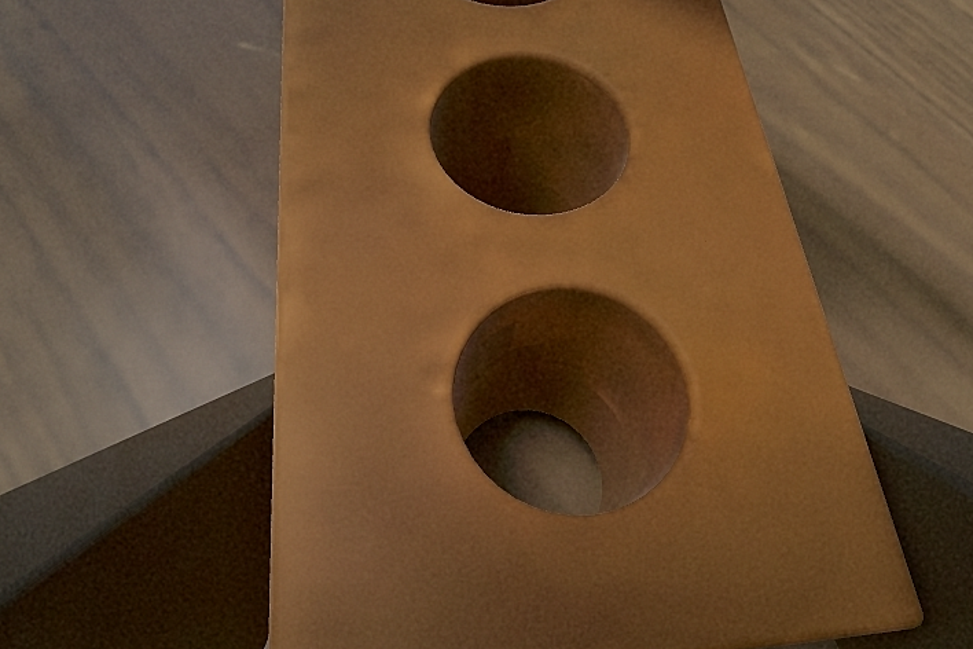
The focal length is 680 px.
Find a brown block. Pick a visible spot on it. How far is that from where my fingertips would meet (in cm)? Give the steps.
Where the fingertips would meet: pixel (525, 413), depth: about 8.1 cm
Brown block: pixel (425, 162), depth: about 6.6 cm
Forward = object depth - fingertip depth = 6.6 - 8.1 = -1.5 cm
Right of the fingertips: about -1.0 cm
Down from the fingertips: about -2.6 cm
Straight-line distance = sqrt(forward^2 + right^2 + down^2) = sqrt((-1.5)^2 + (-1.0)^2 + (-2.6)^2) = 3.2 cm
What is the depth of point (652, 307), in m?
0.06
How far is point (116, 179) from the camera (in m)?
0.11
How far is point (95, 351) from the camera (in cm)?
10.1
